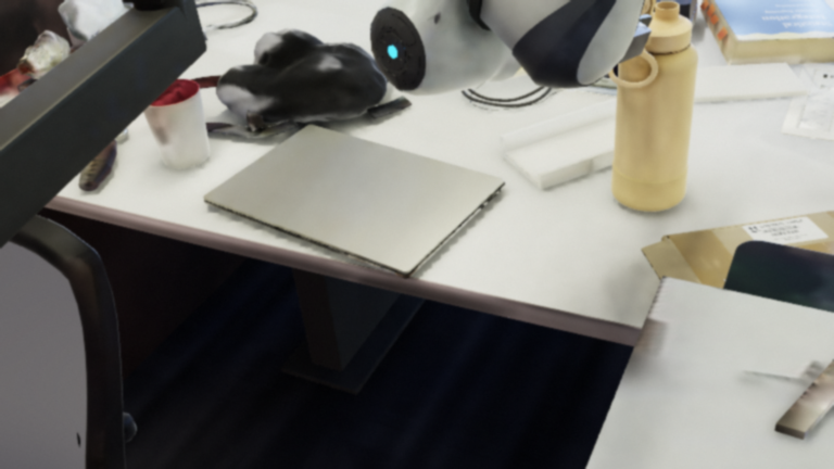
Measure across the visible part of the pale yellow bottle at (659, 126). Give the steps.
Physical span ~ 8.8 cm
Opposite edges: (615, 122), (690, 129)
Apparent span = sqrt((690 - 615)**2 + (129 - 122)**2) = 75 px
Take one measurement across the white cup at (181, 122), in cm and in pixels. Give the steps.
Physical span ~ 7.8 cm
Opposite edges: (150, 128), (205, 119)
Apparent span = sqrt((205 - 150)**2 + (128 - 119)**2) = 56 px
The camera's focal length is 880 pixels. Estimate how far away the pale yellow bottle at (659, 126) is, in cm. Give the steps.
Distance = focal length * physical span / apparent span = 880 * 8.8 / 75 = 103.3 cm
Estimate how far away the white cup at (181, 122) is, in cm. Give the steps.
Distance = focal length * physical span / apparent span = 880 * 7.8 / 56 = 122.6 cm
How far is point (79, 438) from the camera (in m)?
0.803
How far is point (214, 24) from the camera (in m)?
1.721
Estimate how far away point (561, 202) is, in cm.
114.2
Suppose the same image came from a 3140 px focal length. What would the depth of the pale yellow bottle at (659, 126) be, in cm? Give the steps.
Distance = focal length * physical span / apparent span = 3140 * 8.8 / 75 = 368.4 cm
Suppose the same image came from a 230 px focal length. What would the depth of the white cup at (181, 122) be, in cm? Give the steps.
Distance = focal length * physical span / apparent span = 230 * 7.8 / 56 = 32.0 cm
